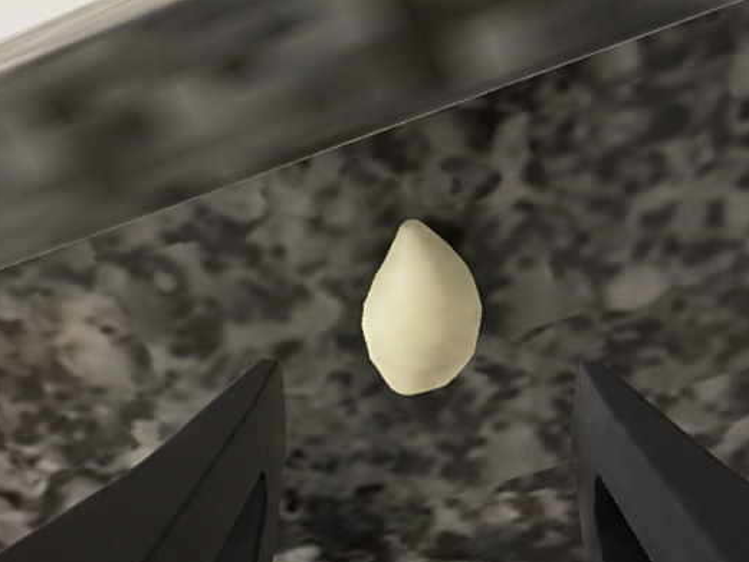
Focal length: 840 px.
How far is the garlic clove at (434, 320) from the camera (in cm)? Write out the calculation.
Physical size ≈ 1.9 cm
Opposite edges: (370, 287), (475, 341)
Size in the image = √((475 − 370)² + (341 − 287)²) = 118 px
Depth = focal length × physical size ÷ size in the image = 840 × 1.9 ÷ 118 = 13.5 cm
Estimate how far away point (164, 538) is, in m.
0.066
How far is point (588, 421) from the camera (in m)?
0.104
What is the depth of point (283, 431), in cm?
11.5
